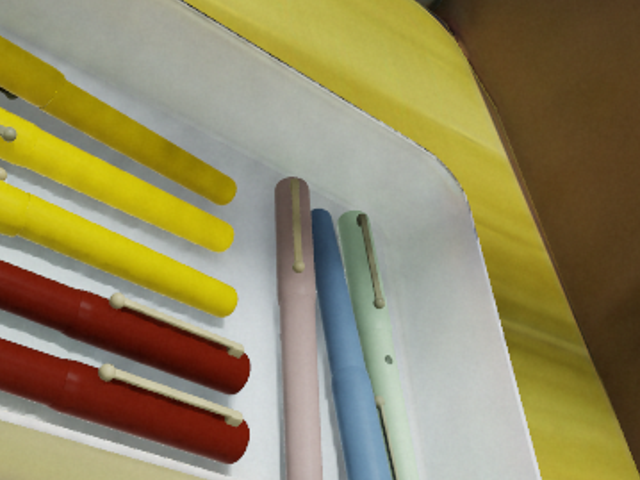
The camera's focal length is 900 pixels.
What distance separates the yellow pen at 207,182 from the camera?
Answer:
33.1 centimetres
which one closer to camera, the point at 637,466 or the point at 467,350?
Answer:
the point at 467,350
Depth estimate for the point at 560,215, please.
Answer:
57.4 centimetres
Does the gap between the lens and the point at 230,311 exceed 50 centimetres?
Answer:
nope
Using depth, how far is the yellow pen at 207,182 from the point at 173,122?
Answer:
3.9 centimetres
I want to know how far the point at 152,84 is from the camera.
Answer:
34.3 centimetres
